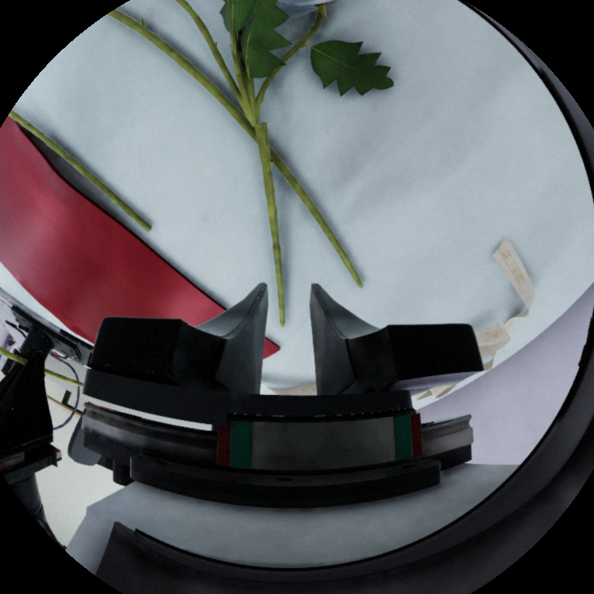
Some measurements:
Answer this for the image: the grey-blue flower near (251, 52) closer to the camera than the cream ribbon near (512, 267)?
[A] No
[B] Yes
B
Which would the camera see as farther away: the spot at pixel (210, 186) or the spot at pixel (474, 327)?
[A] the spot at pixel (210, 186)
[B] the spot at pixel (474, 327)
B
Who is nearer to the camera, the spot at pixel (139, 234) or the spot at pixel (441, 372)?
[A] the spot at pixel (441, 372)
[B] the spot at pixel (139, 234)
A
